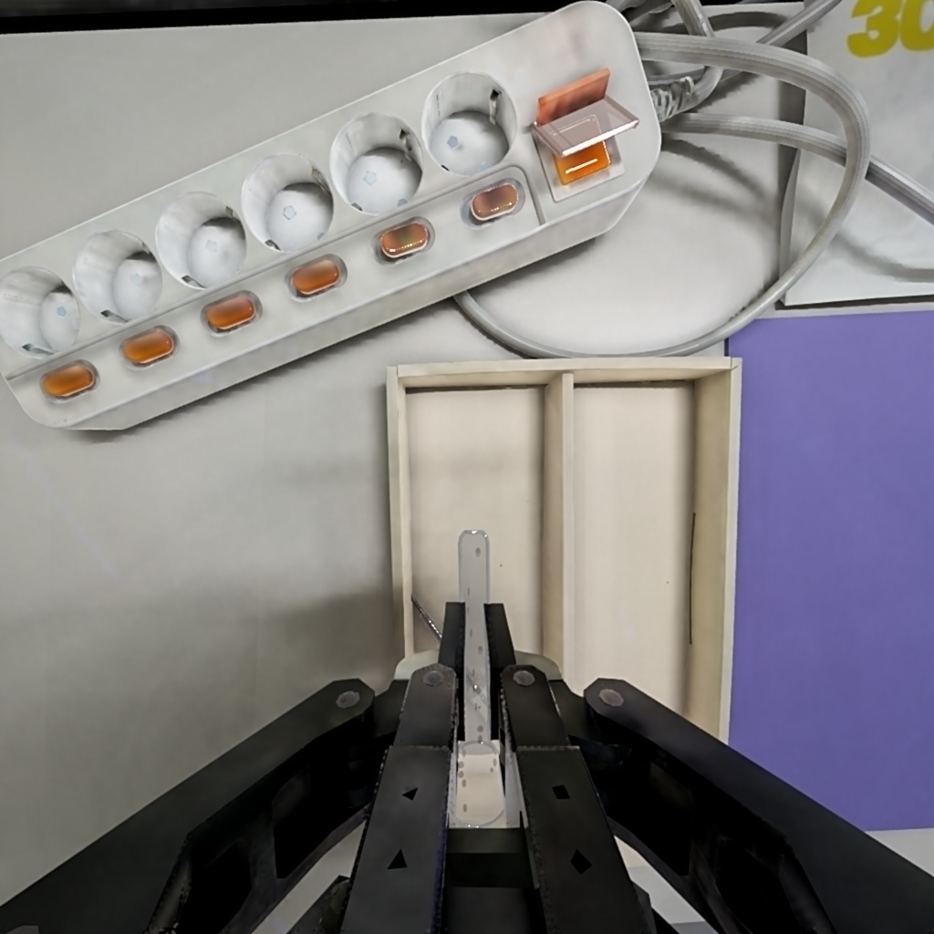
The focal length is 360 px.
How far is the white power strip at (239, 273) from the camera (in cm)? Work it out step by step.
Real size ~ 30.9 cm
Endpoints: (4, 379), (649, 90)
Apparent size = sqrt((649 - 4)**2 + (379 - 90)**2) = 707 px
Depth = focal length * real size / apparent size = 360 * 30.9 / 707 = 15.7 cm
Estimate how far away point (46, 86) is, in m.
0.187
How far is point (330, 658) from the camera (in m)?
0.216
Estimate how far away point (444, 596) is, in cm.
21.3
